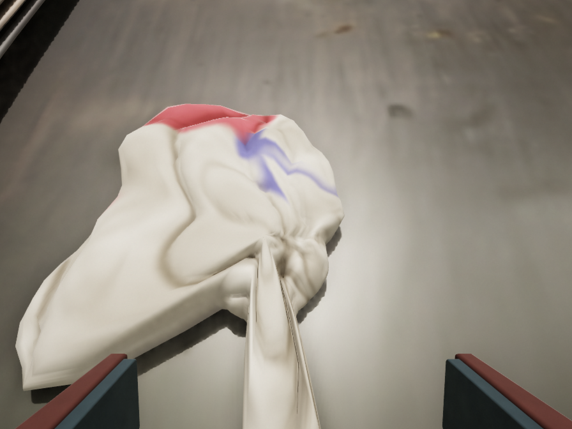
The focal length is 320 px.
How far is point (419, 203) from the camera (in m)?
0.175
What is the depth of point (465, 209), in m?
0.173
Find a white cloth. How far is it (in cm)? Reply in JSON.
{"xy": [252, 224], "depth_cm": 13.3}
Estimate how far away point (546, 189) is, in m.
0.178
